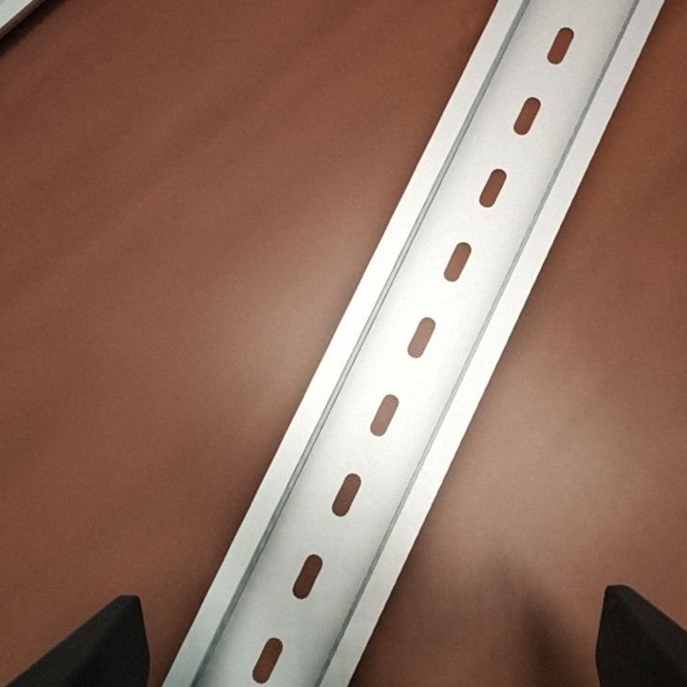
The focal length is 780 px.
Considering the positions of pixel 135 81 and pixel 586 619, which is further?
pixel 135 81

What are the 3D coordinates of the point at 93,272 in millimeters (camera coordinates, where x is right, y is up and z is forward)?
(-61, 17, 189)

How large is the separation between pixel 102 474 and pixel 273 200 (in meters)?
0.076

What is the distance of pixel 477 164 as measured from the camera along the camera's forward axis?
186 millimetres

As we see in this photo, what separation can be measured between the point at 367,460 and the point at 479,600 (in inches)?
1.53

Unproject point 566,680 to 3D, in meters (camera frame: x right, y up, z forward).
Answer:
(0.048, -0.072, 0.167)

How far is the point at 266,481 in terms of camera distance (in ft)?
0.559

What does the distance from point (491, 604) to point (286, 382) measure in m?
0.067

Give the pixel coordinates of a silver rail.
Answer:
(450, 218)

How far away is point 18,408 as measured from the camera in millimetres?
185

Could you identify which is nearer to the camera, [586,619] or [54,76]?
[586,619]

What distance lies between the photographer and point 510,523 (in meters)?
0.173

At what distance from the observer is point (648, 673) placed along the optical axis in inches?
3.56

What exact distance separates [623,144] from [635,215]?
0.018 metres

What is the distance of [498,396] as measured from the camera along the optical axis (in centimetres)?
17.8

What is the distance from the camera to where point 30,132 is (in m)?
0.196

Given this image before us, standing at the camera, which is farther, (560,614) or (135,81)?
(135,81)

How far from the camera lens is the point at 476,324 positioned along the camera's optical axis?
18.0cm
